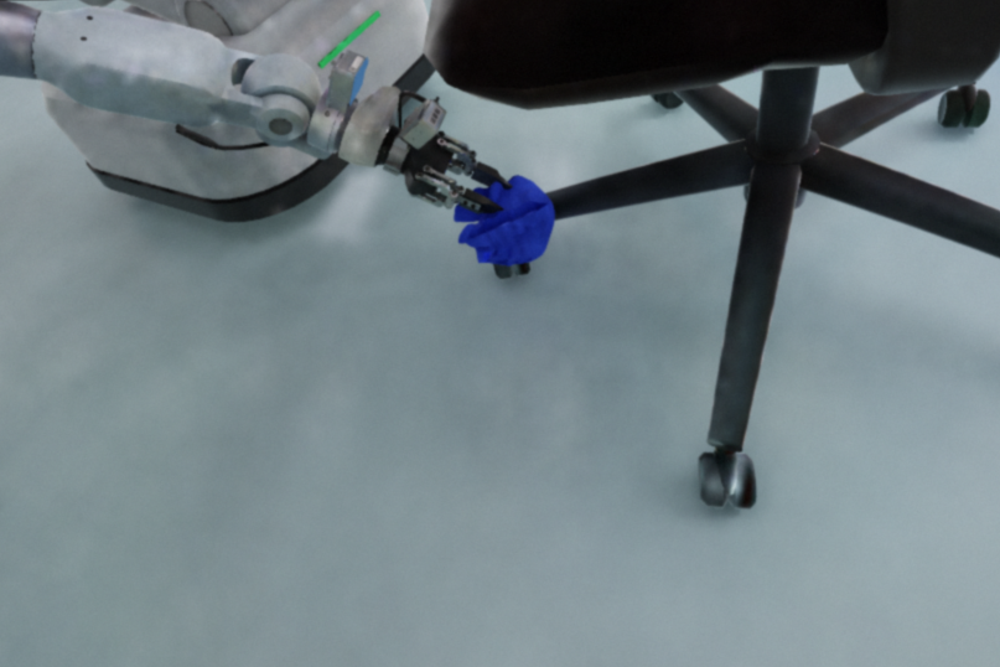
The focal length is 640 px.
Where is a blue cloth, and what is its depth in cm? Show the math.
Location: (501, 242)
Endpoints: (458, 238), (553, 208)
Span in pixels = sqrt((553 - 458)^2 + (238 - 208)^2) = 100 px
Actual span ≈ 12.1 cm
Depth = focal length * actual span / span in pixels = 640 * 12.1 / 100 = 77.4 cm
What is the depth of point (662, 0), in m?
0.355
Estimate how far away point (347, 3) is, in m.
1.018
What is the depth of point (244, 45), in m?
0.965
